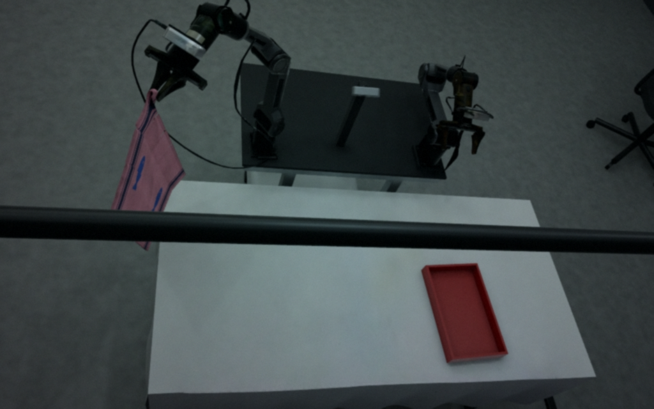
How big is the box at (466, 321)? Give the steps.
True size ≈ 31.9 cm
Endpoints: (451, 264), (477, 359)
Size in pixels = √((477 − 451)² + (359 − 264)²) = 98 px
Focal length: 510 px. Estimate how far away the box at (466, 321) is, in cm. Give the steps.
Depth = focal length × true size ÷ size in pixels = 510 × 31.9 ÷ 98 = 166.0 cm
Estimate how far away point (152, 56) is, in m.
1.095
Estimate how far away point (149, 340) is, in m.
1.433
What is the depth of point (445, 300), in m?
1.669
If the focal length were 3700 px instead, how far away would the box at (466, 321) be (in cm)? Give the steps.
Depth = focal length × true size ÷ size in pixels = 3700 × 31.9 ÷ 98 = 1204.4 cm
